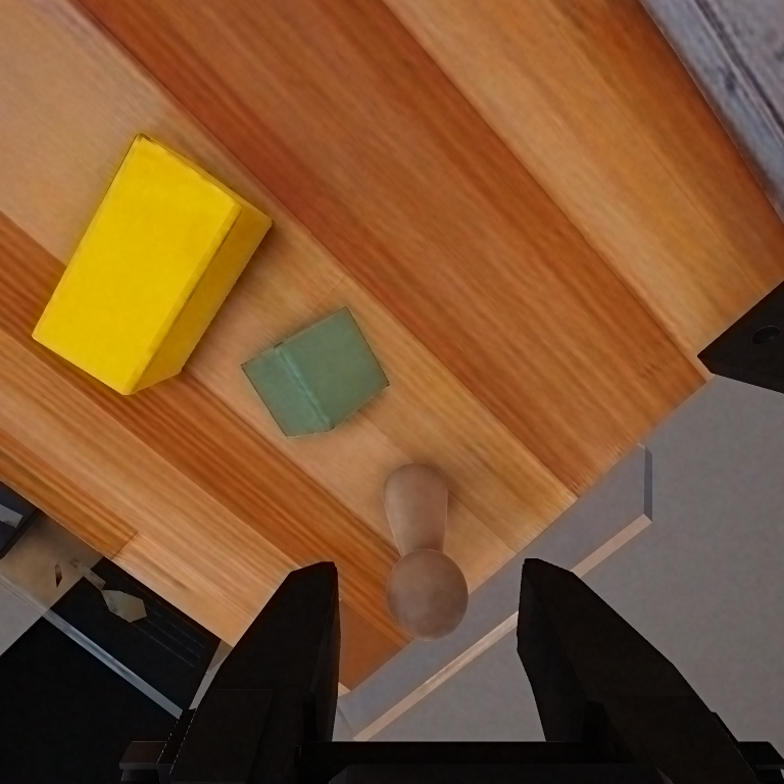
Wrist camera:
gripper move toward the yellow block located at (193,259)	2 inches to the left, 3 inches up, 1 inch forward
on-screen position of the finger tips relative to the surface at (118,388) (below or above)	Below
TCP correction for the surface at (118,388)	3 inches to the left, 2 inches up
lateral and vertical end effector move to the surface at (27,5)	4 inches to the left, 6 inches up
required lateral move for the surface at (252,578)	Left
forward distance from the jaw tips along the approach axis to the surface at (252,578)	2 inches
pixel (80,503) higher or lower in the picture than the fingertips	Higher
